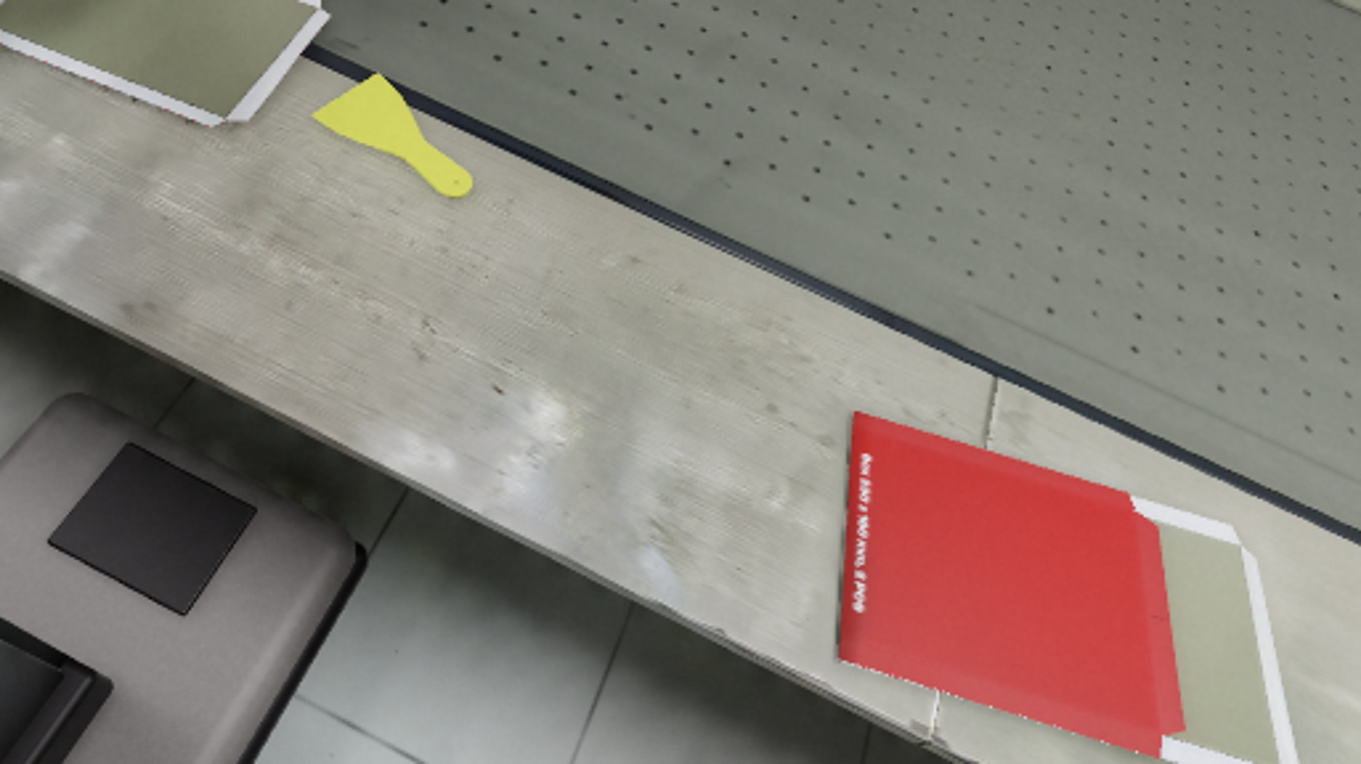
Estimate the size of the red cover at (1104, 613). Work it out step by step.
Real span ≈ 33.6 cm
Opposite edges: (846, 535), (1278, 666)
Span in pixels = sqrt((1278 - 846)^2 + (666 - 535)^2) = 451 px
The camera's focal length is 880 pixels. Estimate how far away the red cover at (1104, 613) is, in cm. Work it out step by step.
Depth = focal length * real span / span in pixels = 880 * 33.6 / 451 = 65.6 cm
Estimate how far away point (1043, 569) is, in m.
0.656
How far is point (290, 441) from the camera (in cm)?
142.3
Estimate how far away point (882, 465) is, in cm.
68.0
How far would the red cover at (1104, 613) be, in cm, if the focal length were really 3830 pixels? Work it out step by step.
Depth = focal length * real span / span in pixels = 3830 * 33.6 / 451 = 285.3 cm
